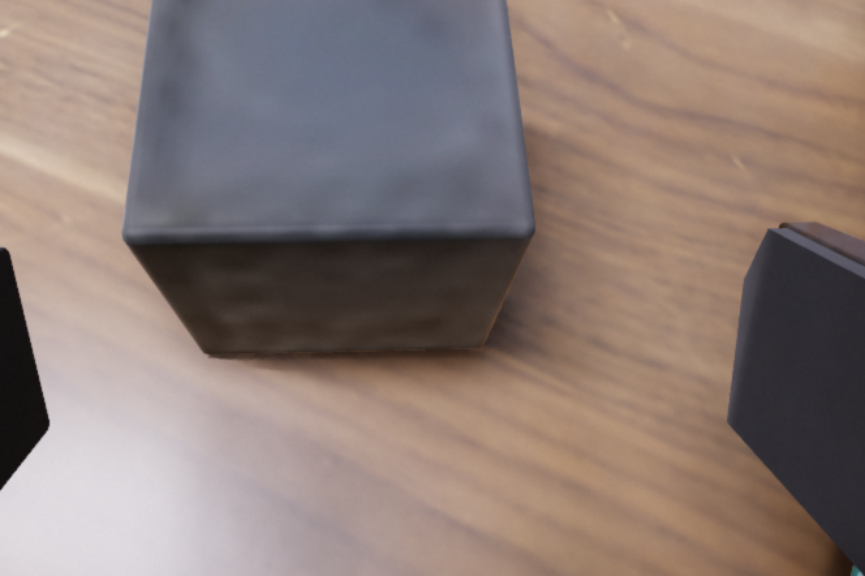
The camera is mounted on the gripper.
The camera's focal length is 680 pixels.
**Question:** Sideways adjustment for the surface at [657, 516]?
Options: 49 millimetres to the left | 49 millimetres to the right
**Answer:** 49 millimetres to the right

**Question:** Does the end effector have to travel left to line up with the surface at [179, 188]?
Options: No | Yes
**Answer:** Yes

**Question:** With depth held fixed, what translation aligns the gripper with the surface at [400, 407]?
Options: 4 millimetres to the right, 34 millimetres down | 4 millimetres to the right, 34 millimetres up
**Answer:** 4 millimetres to the right, 34 millimetres down

